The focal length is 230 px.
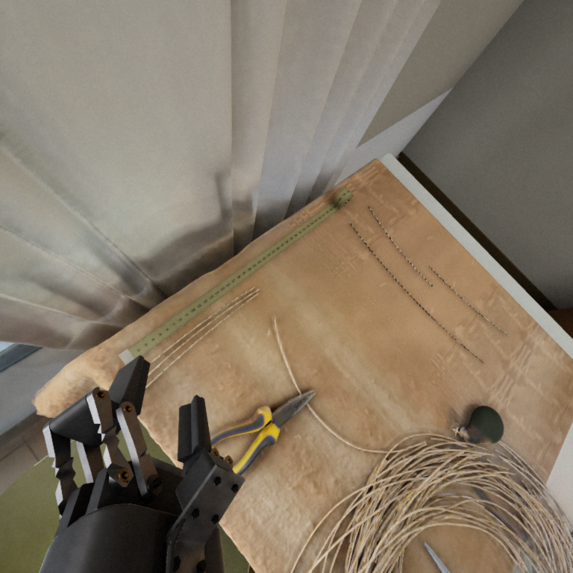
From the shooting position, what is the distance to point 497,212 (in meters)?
1.267

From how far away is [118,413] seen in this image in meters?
0.145

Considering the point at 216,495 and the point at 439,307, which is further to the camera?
the point at 439,307

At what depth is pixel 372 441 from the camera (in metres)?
0.325

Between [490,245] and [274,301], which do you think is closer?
[274,301]

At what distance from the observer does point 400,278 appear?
0.413 m

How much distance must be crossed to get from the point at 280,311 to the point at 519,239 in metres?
1.605

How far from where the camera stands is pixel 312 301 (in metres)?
0.366

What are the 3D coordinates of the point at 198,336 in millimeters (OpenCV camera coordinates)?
(-120, 68, 317)

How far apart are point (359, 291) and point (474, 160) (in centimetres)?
135.3

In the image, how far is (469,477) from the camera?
12.35 inches

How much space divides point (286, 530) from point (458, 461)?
25.4 cm

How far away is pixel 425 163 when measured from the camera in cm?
138.1

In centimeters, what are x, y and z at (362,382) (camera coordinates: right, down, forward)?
(11.4, 14.3, 34.6)

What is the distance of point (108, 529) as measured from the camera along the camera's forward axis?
10.1 centimetres

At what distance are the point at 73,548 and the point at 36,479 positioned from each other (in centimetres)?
68.1
